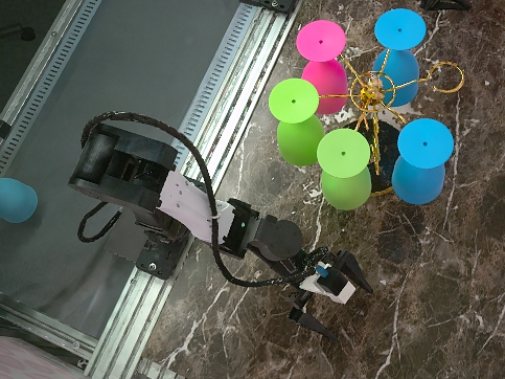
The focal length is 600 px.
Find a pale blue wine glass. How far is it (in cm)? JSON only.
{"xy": [9, 199], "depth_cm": 117.8}
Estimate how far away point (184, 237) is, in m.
1.150
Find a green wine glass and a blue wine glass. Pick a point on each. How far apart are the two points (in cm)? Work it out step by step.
Green wine glass: at (300, 109), depth ≈ 89.5 cm
Blue wine glass: at (413, 182), depth ≈ 92.1 cm
Offset in the image plane ≈ 20.5 cm
Depth offset = 92.1 - 89.5 = 2.6 cm
Straight-line distance = √(offset in the image plane² + depth offset²) = √(20.5² + 2.6²) = 20.7 cm
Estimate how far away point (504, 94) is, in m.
1.173
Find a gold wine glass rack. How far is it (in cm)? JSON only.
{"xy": [385, 153], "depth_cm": 115.0}
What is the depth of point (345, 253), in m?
0.973
